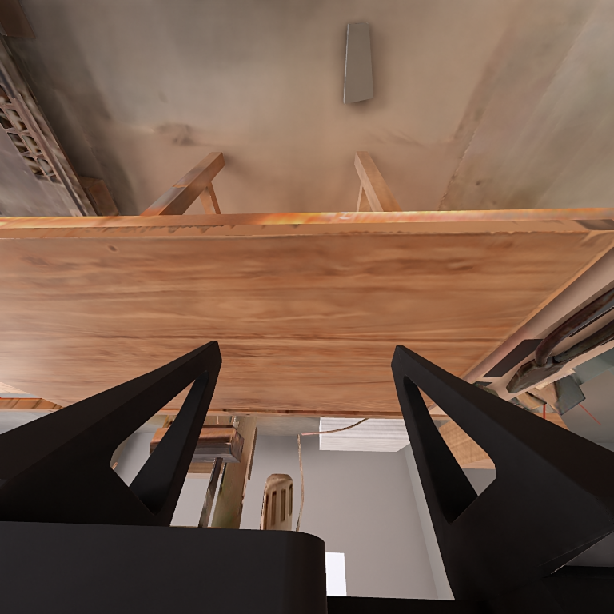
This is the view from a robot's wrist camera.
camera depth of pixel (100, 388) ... 0.33 m.
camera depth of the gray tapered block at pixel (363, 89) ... 0.65 m.
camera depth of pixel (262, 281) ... 0.16 m.
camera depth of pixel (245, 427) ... 0.44 m.
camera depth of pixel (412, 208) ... 0.93 m.
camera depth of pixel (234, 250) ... 0.15 m.
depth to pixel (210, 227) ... 0.14 m.
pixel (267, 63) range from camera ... 0.64 m.
